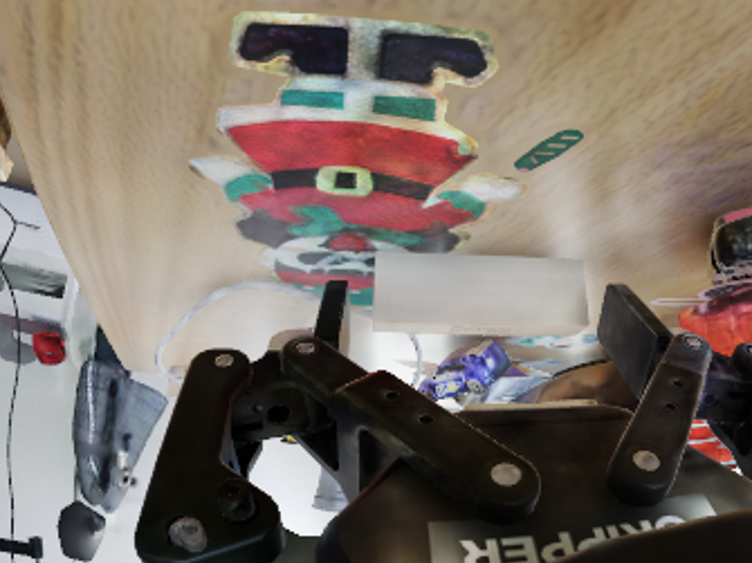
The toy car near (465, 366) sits 11.0 inches from the camera.
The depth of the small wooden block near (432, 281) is 6.7 inches.
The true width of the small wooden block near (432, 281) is 1.1 inches.
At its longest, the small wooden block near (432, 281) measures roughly 3.0 inches.
